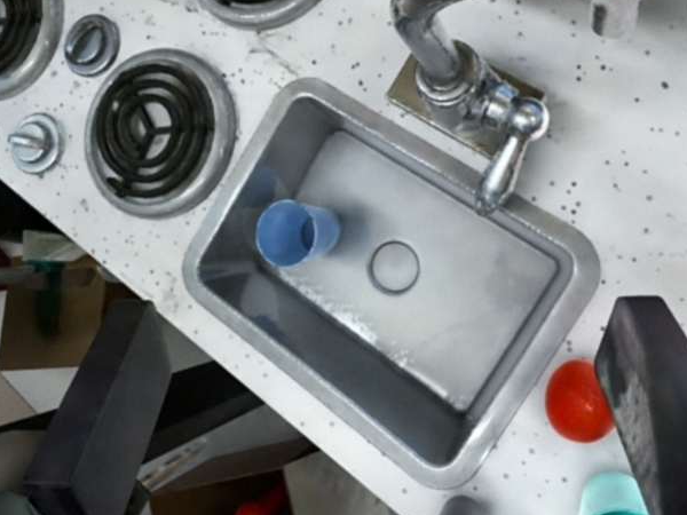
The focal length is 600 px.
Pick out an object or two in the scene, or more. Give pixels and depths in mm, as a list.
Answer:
- blue cup [292, 227]: 480 mm
- sink basin [450, 379]: 454 mm
- tap lever [520, 118]: 319 mm

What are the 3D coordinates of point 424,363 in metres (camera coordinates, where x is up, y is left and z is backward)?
(-0.078, -0.061, -0.461)

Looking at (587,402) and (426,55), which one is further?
(587,402)

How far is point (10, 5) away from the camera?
49.9cm

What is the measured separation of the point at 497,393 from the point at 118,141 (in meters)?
0.330

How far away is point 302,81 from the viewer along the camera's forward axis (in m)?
0.422

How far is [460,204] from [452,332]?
96mm

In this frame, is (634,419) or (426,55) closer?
(634,419)

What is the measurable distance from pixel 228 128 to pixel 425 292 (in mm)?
191

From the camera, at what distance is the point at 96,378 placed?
0.097 m

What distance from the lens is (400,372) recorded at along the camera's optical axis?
0.466 m

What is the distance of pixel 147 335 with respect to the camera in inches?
4.34

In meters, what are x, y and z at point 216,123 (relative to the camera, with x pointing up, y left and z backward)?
(0.099, 0.092, -0.434)

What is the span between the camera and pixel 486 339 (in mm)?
444

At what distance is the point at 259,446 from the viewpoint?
3.496 ft

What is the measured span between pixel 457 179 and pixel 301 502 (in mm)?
627

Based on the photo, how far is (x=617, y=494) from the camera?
0.315m

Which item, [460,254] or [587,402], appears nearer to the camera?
[587,402]
